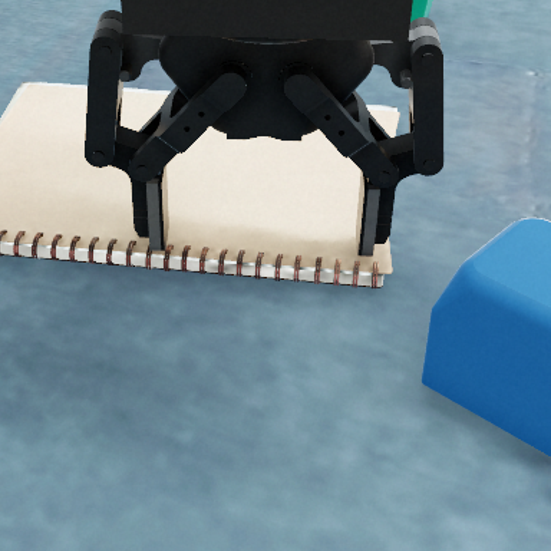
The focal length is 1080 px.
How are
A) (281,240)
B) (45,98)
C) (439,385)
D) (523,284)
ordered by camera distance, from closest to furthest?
(523,284) < (439,385) < (281,240) < (45,98)

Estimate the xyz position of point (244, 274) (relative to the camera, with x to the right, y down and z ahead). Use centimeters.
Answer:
(-1.4, 0.0, 48.3)

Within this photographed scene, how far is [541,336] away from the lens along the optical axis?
1.244 feet

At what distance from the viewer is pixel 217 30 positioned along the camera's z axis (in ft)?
1.116

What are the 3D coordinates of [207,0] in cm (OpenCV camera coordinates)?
(-2.1, -8.5, 33.4)

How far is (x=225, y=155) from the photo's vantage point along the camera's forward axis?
1.803 feet

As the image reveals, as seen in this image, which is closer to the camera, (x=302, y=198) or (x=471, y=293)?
(x=471, y=293)

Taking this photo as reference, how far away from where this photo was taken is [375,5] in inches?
13.17

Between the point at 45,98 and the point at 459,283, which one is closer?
the point at 459,283

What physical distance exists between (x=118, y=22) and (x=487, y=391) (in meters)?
0.202

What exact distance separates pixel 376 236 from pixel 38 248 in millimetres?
153

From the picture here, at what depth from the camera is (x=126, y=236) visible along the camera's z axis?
49.3 centimetres

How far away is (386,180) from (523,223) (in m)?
0.061

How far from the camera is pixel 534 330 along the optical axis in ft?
1.248

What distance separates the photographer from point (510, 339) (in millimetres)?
388

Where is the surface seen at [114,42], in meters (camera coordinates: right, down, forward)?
(-0.062, -0.089, 0.414)

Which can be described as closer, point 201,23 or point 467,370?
point 201,23

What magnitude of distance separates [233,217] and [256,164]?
0.158ft

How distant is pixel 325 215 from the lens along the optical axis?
50.9 cm

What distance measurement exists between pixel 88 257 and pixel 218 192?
0.250 feet

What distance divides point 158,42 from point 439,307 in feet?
0.491

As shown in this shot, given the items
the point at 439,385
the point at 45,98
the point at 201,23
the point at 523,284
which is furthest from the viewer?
the point at 45,98

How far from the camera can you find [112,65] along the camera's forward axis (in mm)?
420
